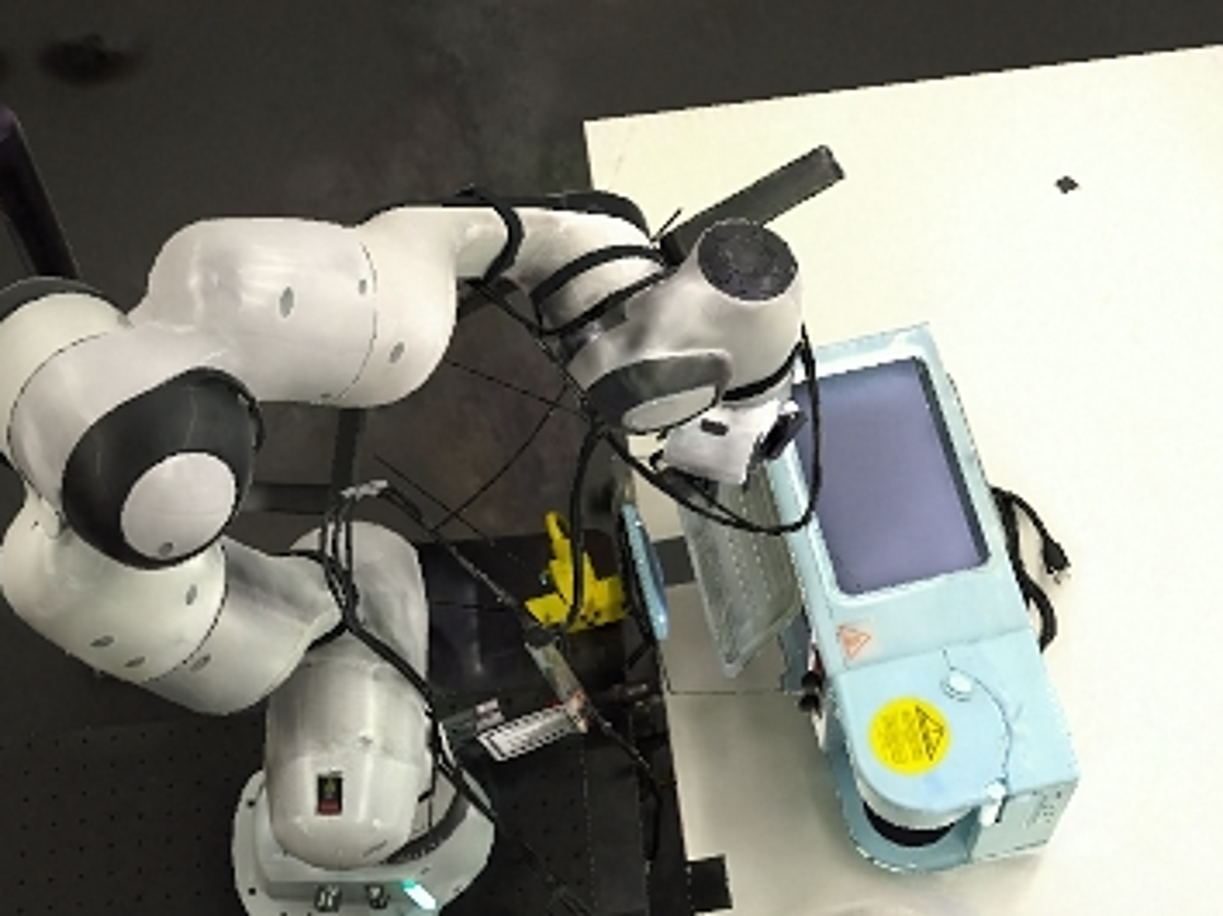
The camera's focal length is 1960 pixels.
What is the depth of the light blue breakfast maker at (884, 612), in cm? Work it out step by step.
Physical size ≈ 31.8 cm
Edges: (667, 685), (1011, 571)
Apparent size = sqrt((1011 - 667)^2 + (685 - 571)^2) = 362 px
Depth = focal length * physical size / apparent size = 1960 * 31.8 / 362 = 172.2 cm
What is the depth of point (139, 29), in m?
3.149
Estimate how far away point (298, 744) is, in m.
1.339
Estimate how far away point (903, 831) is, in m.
1.739
